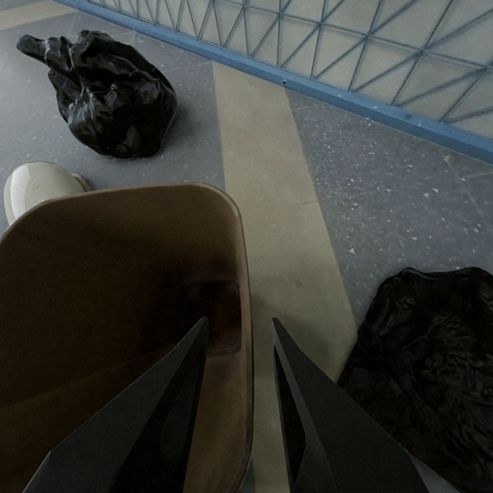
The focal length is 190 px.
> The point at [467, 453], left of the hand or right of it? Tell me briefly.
Right, as far as I can tell.
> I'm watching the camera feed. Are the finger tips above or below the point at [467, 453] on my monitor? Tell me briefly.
In the photo, the finger tips are above the point at [467, 453].
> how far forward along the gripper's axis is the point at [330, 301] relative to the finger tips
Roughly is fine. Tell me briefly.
19 cm from the fingertips.
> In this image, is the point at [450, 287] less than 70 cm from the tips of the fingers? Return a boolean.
True
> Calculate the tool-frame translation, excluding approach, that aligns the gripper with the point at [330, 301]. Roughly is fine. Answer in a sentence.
The alignment correction needed for the point at [330, 301] in the gripper frame is 16 cm to the right and 15 cm down.
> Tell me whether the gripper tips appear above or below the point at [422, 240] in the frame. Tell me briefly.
The gripper tips appear below the point at [422, 240] in the frame.
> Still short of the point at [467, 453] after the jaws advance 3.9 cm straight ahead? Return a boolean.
False
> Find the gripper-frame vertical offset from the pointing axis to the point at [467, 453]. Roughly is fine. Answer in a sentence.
Move 25 cm down.
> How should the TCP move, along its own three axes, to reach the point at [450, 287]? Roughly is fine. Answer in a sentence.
The hand-frame displacement from the fingertips to the point at [450, 287] is 32 cm to the right, 9 cm down and 15 cm forward.
